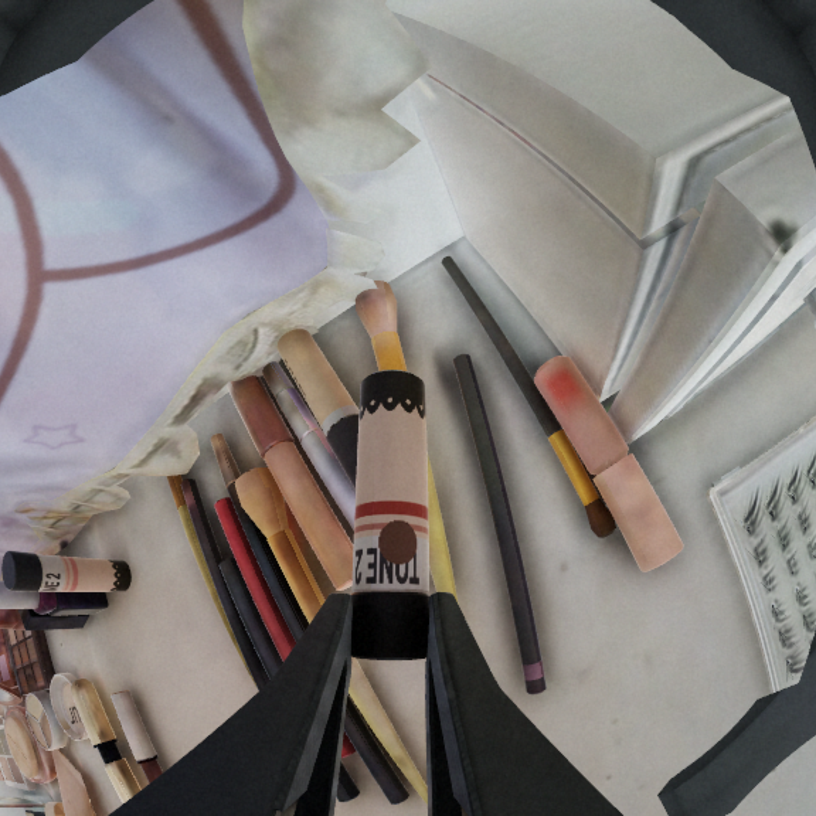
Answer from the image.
<question>Please give the horizontal and the vertical move that line up the jaws with the pink tube at 598,454.</question>
<answer>Right: 6.7 cm, up: 1.3 cm.</answer>
<question>The gripper must shift which way to line up with the black eyeliner pencil at 499,516, left or right?</question>
<answer>Right.</answer>
<question>how far is the black eyeliner pencil at 499,516 in front of gripper along the direction its pointing</question>
<answer>5.2 cm.</answer>
<question>what's the forward distance to the pink tube at 598,454 from the fingertips along the gripper's axis</question>
<answer>5.0 cm.</answer>
